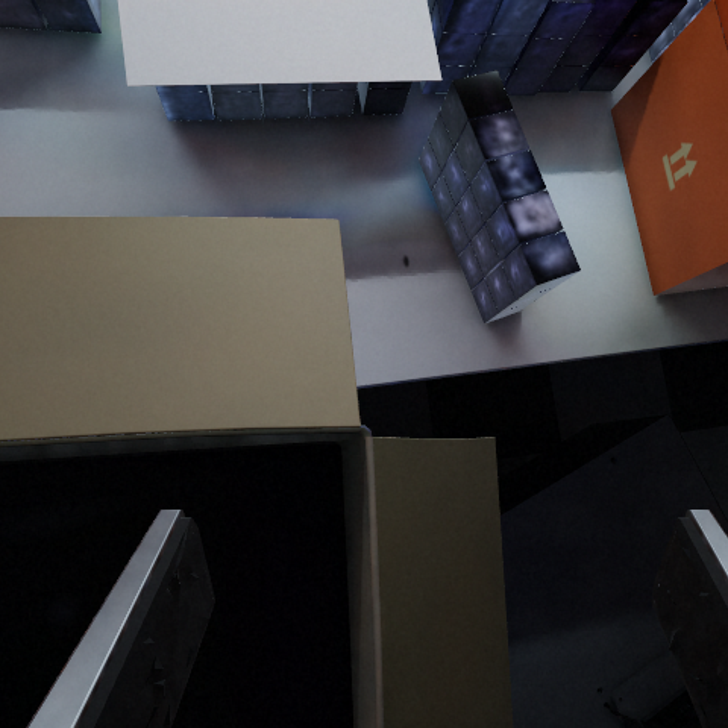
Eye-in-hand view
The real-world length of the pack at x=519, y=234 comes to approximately 19.6 centimetres.
